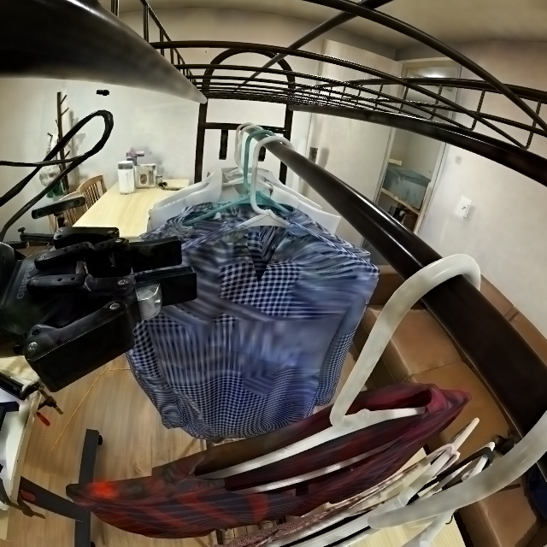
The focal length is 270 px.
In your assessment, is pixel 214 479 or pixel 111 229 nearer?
pixel 214 479

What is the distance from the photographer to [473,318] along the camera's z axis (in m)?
0.062

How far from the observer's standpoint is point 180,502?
0.145m

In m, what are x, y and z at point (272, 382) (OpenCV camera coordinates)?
(-0.003, 0.239, 0.563)

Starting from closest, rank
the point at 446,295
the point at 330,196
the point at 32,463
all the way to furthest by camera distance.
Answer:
the point at 446,295
the point at 330,196
the point at 32,463

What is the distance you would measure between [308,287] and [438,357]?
1.399 metres

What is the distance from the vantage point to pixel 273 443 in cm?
13.1

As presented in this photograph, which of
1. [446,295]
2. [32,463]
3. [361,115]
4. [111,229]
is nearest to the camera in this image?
[446,295]

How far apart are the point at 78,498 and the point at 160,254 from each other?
20.6 centimetres

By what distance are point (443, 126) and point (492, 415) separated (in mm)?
1613

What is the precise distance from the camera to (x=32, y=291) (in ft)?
0.356

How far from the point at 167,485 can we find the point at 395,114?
0.359 m

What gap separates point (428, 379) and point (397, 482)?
4.248 feet

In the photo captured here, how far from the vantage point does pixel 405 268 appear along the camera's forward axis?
9.2cm

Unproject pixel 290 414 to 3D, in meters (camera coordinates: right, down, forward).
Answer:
(0.047, 0.396, 0.694)

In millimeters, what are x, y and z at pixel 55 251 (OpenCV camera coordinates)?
(-142, -14, 137)

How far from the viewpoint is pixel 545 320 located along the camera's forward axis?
100.8 cm

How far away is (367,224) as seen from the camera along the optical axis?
11.6 centimetres

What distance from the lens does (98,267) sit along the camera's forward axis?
158mm

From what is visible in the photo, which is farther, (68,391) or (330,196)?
(68,391)

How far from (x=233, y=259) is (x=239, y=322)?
0.127 m

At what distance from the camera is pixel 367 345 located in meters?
0.083

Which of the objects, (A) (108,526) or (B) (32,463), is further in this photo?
(B) (32,463)
